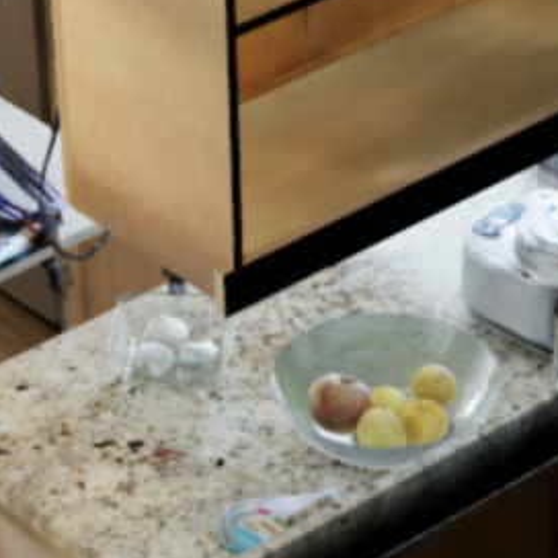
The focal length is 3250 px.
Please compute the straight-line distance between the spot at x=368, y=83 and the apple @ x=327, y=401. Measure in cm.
44
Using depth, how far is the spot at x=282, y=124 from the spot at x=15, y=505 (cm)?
63
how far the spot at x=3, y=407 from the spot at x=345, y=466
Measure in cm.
47
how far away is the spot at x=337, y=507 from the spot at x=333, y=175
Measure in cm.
42
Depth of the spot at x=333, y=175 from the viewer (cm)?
379
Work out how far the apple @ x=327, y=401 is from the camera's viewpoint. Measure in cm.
415
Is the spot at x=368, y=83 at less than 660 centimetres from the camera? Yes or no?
Yes.
